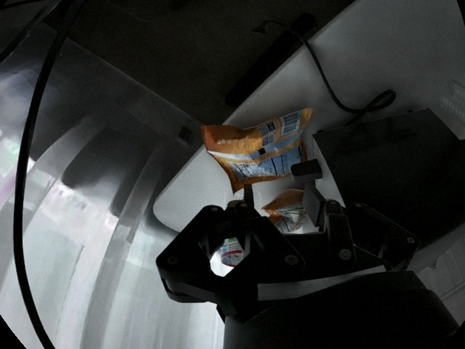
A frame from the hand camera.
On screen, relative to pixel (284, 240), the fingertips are higher.
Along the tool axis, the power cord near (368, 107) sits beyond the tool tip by 7.0 centimetres.
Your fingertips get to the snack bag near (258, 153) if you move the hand 1.0 centimetres to the left, 1.6 centimetres up and 8.4 centimetres forward.
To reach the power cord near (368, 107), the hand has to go right.
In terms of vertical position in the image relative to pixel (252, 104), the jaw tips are further down.
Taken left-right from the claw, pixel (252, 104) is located 1.8 centimetres to the left.
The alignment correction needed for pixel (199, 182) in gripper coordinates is 10.8 centimetres to the left and 5.6 centimetres down.
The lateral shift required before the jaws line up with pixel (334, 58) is 8.3 centimetres to the right.
